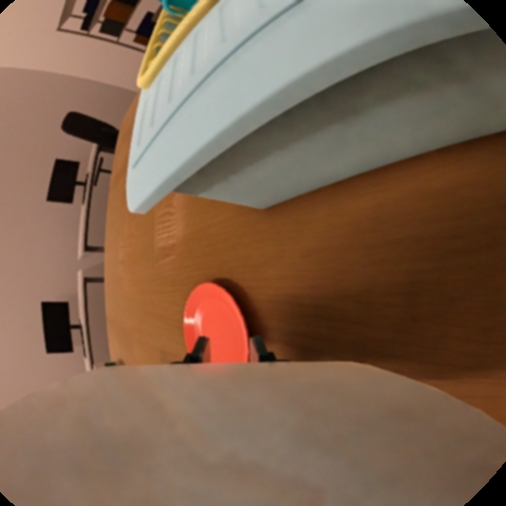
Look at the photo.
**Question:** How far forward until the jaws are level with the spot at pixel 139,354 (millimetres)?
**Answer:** About 265mm, forward only.

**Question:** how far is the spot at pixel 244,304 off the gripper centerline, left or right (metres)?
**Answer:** Best guess: 0.011m right.

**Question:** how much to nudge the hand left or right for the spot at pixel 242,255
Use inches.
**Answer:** About 0.4in right, I think.

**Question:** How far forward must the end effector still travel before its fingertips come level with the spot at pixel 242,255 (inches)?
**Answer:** 1.6in from the fingertips.

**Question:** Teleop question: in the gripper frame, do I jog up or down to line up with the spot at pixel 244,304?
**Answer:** Go up.

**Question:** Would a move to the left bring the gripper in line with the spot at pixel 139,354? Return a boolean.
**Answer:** true

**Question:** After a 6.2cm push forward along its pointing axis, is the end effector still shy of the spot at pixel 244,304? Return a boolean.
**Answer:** false

